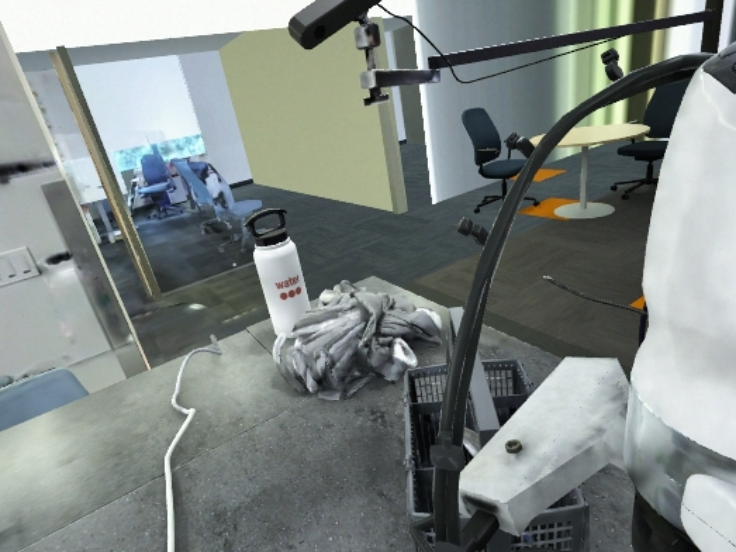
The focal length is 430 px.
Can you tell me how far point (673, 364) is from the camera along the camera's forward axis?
160 mm

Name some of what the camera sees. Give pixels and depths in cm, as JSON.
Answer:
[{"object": "crumpled grey cloth", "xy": [339, 335], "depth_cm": 76.0}, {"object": "white power cable", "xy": [170, 524], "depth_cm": 53.6}, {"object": "white water bottle", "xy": [289, 304], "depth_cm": 91.4}]

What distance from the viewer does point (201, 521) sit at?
0.549 m

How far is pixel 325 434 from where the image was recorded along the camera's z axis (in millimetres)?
659

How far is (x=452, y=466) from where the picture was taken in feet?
0.413

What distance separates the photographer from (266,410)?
0.741m

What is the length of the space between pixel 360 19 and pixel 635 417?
1.801 ft

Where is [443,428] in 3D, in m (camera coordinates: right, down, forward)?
(0.024, 0.049, 0.139)

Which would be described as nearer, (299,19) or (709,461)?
(709,461)

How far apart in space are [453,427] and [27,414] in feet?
4.394

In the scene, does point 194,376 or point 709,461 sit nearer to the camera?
point 709,461

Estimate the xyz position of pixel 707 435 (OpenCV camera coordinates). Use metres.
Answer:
(0.117, 0.055, 0.150)

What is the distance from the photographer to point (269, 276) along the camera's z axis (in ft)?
2.915

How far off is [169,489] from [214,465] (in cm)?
6.6

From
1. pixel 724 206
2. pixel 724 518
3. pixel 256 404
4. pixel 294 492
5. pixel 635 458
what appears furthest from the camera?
pixel 256 404

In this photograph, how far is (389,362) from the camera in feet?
2.467

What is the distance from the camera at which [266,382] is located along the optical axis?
81.9 centimetres

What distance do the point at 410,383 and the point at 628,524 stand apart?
273 millimetres
